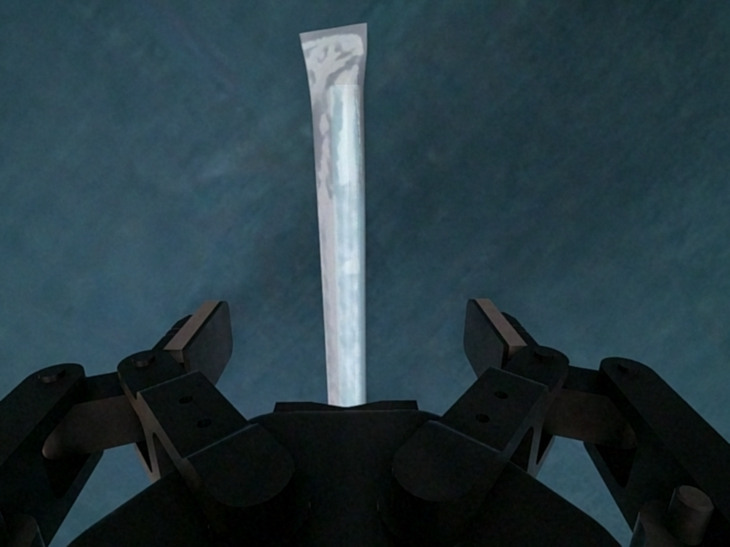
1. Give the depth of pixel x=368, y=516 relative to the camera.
Its depth is about 6.2 cm.
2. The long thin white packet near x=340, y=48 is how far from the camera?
Somewhere near 13.8 cm.
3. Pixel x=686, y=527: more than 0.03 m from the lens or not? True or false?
true
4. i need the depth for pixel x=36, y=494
Somewhere near 7.9 cm.
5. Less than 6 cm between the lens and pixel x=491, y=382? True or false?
false
